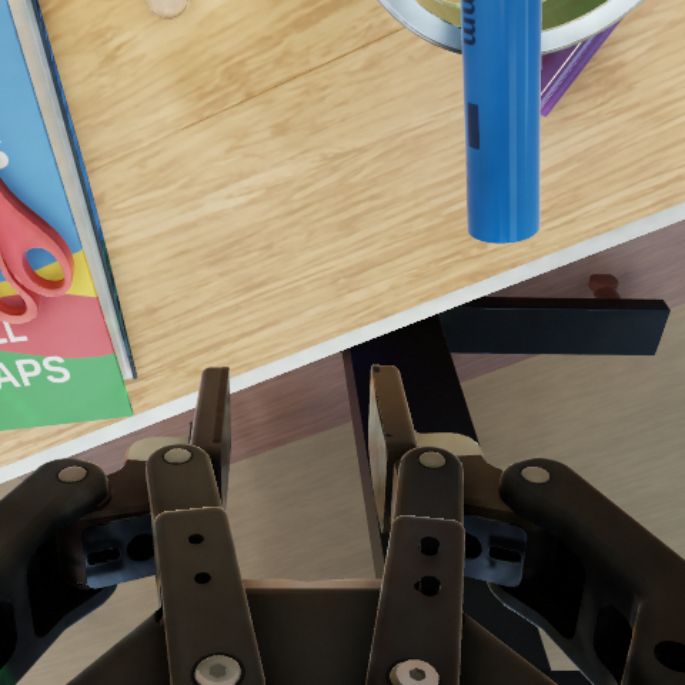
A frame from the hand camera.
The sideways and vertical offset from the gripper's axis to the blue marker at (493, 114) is 45 millimeters right and 62 millimeters up.
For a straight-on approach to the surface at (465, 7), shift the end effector 37 millimeters right and 85 millimeters up.
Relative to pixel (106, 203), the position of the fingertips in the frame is lower.
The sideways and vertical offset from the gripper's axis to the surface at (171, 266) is 59 millimeters left and 54 millimeters down.
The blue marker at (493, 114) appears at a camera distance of 207 millimeters.
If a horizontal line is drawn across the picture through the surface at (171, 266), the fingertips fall below it.
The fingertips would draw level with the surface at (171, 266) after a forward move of 228 millimeters.
